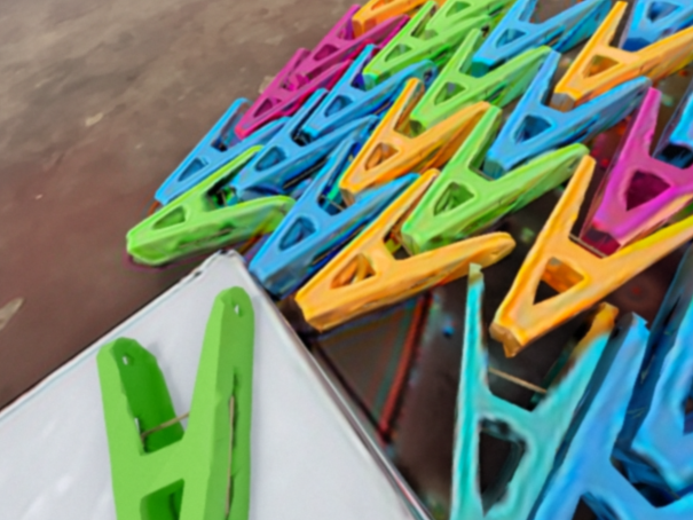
[request] Tell me how far into the scene pixel (218, 141) sits, measured from the camera.
[reply] About 12.7 centimeters
[request] Can you tell how far the orange peg at (388, 284) is from the camera?
[reply] About 7.6 centimeters
[request] From the camera, how far is the green peg at (453, 189)?
[reply] About 8.6 centimeters
